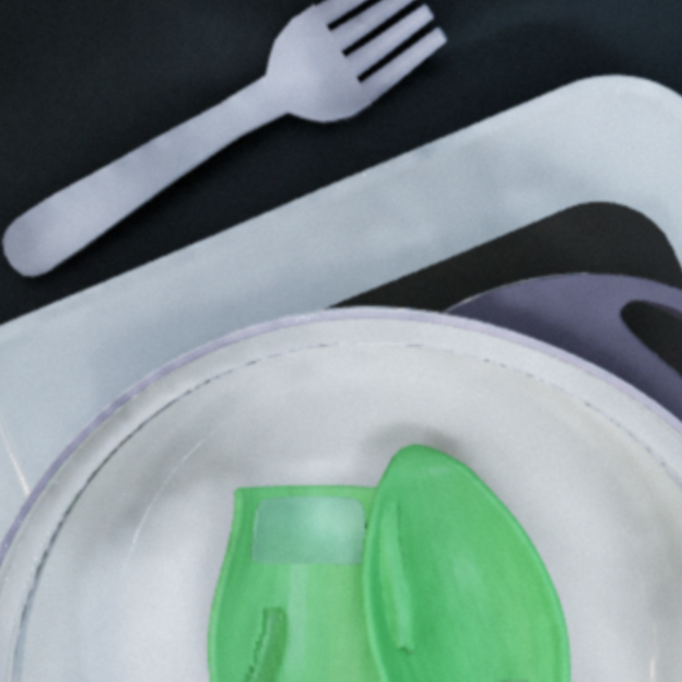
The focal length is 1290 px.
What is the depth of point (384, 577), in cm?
21.6
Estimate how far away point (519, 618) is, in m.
0.219
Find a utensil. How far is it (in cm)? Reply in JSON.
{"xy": [91, 208], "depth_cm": 26.9}
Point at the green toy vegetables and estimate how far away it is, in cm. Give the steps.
Position in the image: (419, 593)
Edge pixels: (361, 562), (542, 562)
Size in the image = 542 - 361 = 181 px
True size ≈ 3.1 cm
Depth = focal length × true size / size in the image = 1290 × 3.1 / 181 = 22.1 cm
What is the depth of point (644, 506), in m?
0.217
